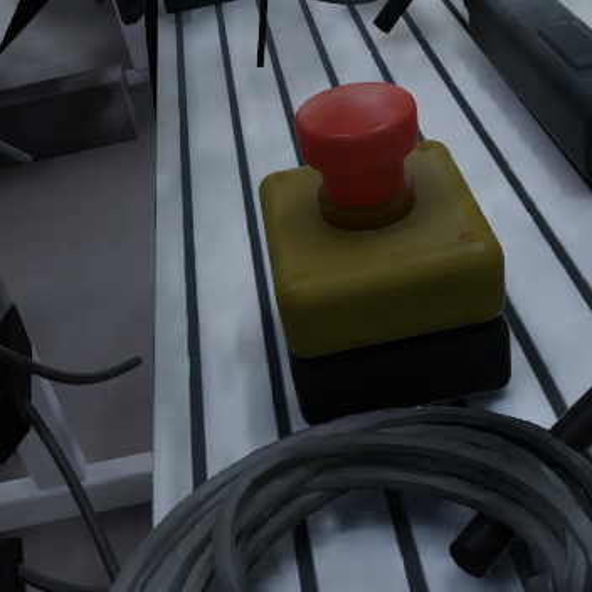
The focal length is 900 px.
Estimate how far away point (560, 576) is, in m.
0.219
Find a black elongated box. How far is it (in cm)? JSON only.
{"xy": [539, 52], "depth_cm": 42.1}
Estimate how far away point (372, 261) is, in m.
0.271
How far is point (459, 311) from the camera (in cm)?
27.7
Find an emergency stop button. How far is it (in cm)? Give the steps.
Position in the image: (404, 251)
Endpoints: (270, 265), (490, 226)
Span in pixels = √((490 - 270)² + (265 - 226)²) = 223 px
Actual span ≈ 6.9 cm
Distance = focal length × actual span / span in pixels = 900 × 6.9 / 223 = 27.8 cm
